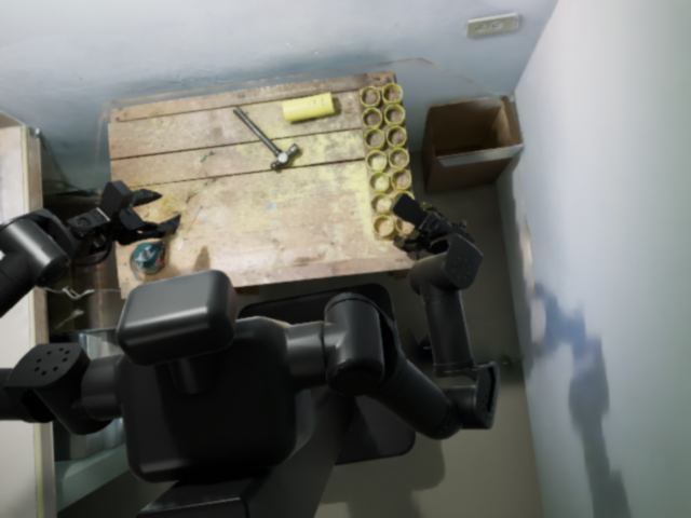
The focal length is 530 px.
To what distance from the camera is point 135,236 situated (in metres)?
1.152

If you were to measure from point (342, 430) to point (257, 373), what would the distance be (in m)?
0.945

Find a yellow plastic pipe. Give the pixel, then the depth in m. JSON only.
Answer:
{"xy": [296, 109], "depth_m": 1.361}

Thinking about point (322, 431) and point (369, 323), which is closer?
point (369, 323)

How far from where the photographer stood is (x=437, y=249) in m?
1.083

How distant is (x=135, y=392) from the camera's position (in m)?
0.773

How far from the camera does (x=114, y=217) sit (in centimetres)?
108.1

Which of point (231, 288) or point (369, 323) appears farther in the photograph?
point (369, 323)

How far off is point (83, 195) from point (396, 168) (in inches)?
49.93

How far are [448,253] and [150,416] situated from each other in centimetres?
57.5

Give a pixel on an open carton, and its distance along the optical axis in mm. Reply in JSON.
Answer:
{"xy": [474, 125], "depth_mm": 2014}

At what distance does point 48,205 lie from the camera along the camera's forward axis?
2.038 meters

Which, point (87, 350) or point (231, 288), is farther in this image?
point (87, 350)

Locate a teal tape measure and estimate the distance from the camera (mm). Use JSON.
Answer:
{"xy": [150, 250], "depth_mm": 1383}

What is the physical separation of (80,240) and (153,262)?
0.337 m

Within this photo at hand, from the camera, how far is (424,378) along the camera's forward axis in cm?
88.5

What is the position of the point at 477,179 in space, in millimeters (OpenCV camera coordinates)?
(527, -316, 2130)

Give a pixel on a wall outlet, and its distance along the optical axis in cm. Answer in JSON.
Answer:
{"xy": [486, 26], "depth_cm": 136.0}

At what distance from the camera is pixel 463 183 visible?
217.1 centimetres

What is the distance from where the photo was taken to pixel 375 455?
73.73 inches

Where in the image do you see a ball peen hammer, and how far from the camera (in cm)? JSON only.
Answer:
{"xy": [283, 159], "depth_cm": 137.5}

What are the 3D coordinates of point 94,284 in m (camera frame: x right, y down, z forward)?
(-1.111, 0.112, 2.364)
